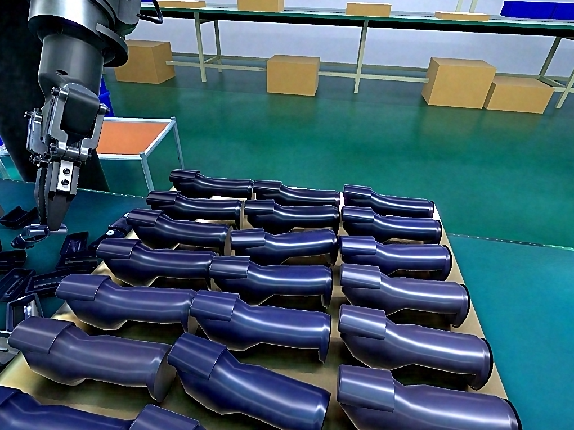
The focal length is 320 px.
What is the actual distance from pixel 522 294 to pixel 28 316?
0.401 m

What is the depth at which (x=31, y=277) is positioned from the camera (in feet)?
0.861

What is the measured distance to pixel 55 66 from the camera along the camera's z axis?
0.924 feet

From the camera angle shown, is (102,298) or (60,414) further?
(102,298)

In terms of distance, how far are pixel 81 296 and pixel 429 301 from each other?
23.6 centimetres

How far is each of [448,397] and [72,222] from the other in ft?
1.208

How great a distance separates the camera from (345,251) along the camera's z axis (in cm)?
25.3

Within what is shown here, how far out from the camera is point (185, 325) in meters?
0.211

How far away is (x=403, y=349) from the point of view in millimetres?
190

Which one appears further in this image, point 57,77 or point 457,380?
point 57,77

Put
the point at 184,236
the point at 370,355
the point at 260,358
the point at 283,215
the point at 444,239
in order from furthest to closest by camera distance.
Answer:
the point at 444,239 → the point at 283,215 → the point at 184,236 → the point at 260,358 → the point at 370,355

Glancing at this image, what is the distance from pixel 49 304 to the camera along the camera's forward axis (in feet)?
0.829

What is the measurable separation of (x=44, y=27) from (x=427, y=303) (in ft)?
1.297

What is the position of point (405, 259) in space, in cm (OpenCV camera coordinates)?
(9.5, 3.6, 25.5)

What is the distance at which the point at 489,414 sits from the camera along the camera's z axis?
160 mm

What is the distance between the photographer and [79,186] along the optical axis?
0.586 metres

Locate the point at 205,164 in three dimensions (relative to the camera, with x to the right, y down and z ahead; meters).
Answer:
(-0.560, -0.346, 2.171)
